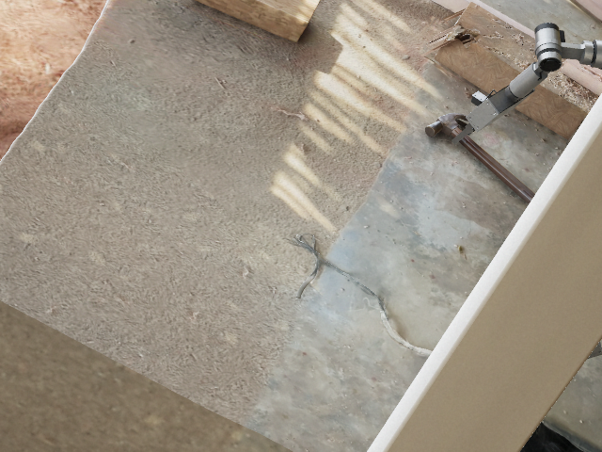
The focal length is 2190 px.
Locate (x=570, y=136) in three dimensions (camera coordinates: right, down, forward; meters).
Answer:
(0.626, -0.209, 5.085)

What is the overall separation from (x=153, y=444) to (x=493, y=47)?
1.535m

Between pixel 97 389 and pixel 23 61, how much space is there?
1006mm

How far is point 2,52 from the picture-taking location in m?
4.740

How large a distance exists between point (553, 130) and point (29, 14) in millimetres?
1237

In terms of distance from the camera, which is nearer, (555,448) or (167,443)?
(167,443)

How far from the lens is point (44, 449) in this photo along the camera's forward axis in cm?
386.4

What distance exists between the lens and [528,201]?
15.943ft

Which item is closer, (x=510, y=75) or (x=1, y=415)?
(x=1, y=415)

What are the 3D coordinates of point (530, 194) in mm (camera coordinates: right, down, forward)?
(508, -70, 4859)

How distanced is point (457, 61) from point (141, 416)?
57.61 inches

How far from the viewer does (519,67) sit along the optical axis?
5.052m

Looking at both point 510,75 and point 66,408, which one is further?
point 510,75

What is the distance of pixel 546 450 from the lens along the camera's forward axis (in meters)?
4.320

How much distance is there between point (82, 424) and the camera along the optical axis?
3938 mm

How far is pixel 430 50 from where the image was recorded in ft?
16.694

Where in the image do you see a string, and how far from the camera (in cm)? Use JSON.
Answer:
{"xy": [309, 278], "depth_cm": 442.3}

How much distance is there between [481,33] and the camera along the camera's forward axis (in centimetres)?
508.3
